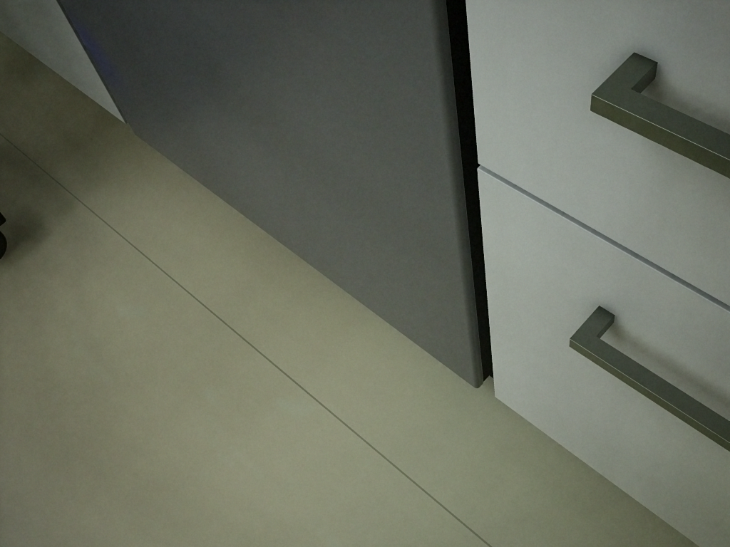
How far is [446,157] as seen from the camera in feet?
1.760

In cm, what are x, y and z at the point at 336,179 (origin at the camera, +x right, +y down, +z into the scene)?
(-2.4, -7.9, 69.8)

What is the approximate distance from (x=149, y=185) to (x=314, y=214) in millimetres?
460

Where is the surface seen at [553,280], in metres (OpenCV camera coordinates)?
(0.125, 0.004, 0.551)

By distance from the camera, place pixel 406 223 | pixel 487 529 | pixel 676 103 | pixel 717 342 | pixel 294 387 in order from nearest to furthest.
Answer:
1. pixel 676 103
2. pixel 717 342
3. pixel 406 223
4. pixel 487 529
5. pixel 294 387

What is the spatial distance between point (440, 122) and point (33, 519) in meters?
0.680

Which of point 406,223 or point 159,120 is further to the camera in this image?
point 159,120

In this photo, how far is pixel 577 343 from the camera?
517mm

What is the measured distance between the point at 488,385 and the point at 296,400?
0.217 meters

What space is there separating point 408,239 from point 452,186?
12.2 centimetres

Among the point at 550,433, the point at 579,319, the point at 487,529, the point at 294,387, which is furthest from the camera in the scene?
the point at 294,387

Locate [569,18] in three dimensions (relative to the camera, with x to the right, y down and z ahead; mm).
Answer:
(92, -115, 376)

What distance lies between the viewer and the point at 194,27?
0.691 metres

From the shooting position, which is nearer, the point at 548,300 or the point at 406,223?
the point at 548,300

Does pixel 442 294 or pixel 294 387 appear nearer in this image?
pixel 442 294

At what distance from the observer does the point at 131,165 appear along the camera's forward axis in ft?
3.941

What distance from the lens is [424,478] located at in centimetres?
86.7

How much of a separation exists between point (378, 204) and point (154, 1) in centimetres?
26.8

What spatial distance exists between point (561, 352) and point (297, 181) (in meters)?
0.295

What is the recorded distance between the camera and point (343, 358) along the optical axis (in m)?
0.964

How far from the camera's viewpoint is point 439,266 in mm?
667

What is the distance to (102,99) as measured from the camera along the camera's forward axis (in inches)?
43.03

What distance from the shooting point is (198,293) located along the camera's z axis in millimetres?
1052
